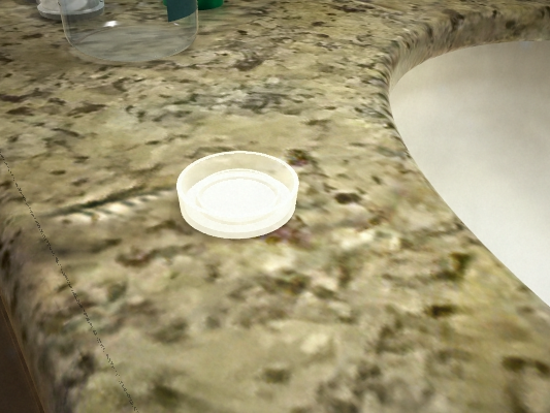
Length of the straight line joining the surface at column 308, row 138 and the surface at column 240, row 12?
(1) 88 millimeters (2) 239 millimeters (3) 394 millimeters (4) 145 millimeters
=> (4) 145 millimeters
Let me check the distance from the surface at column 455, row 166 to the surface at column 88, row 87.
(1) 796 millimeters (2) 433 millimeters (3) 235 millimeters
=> (3) 235 millimeters
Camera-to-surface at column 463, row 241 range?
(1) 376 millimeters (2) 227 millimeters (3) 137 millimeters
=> (3) 137 millimeters
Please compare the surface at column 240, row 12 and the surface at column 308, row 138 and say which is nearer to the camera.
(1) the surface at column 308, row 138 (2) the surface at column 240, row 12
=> (1) the surface at column 308, row 138
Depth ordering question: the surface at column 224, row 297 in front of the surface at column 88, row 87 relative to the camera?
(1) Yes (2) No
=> (1) Yes
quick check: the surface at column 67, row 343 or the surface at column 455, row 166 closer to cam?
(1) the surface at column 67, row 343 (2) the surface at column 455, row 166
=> (1) the surface at column 67, row 343
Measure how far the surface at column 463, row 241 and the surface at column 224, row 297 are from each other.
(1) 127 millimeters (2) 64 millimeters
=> (2) 64 millimeters
